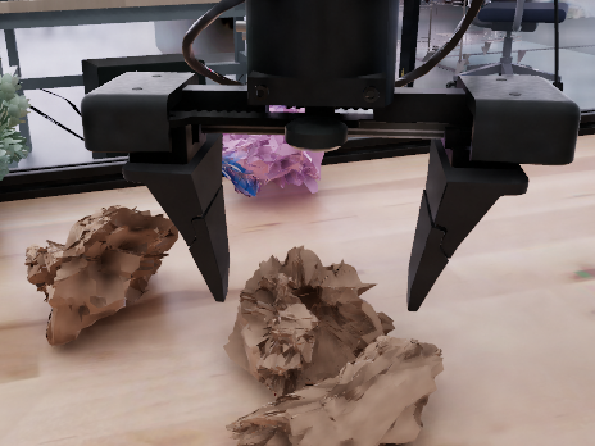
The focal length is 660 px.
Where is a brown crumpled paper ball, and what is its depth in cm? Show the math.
Pixel: (99, 282)
Edges: (78, 220), (124, 307)
Size in the image = √((124 − 78)² + (307 − 220)²) = 98 px
Actual size ≈ 4.6 cm
Depth = focal length × actual size / size in the image = 660 × 4.6 / 98 = 31.0 cm
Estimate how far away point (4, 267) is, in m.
0.388
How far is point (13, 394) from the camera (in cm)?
27.7
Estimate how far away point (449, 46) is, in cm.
35.8
